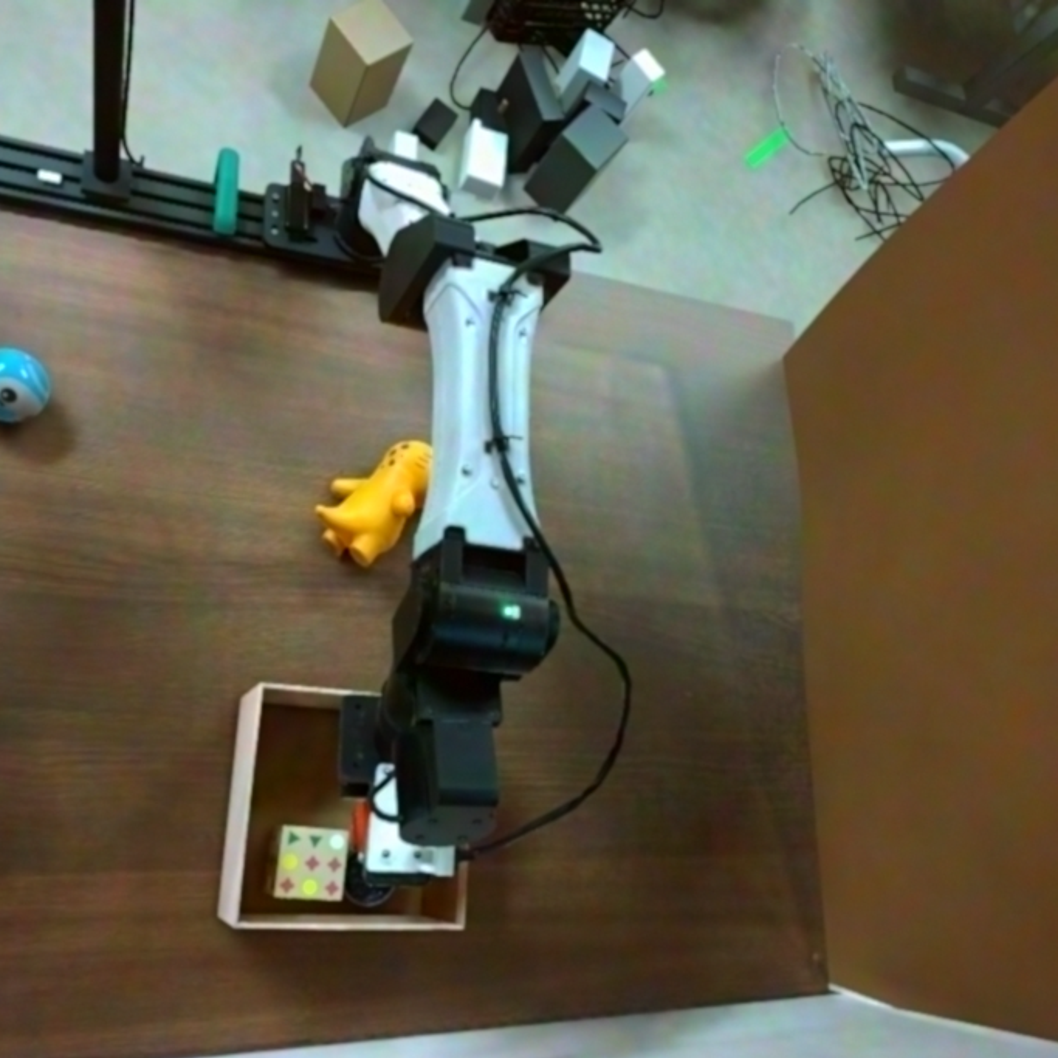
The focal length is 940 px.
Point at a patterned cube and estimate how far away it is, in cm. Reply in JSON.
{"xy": [296, 866], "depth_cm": 76.5}
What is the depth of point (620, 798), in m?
0.957
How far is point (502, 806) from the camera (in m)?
0.906
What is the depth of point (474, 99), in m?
1.972
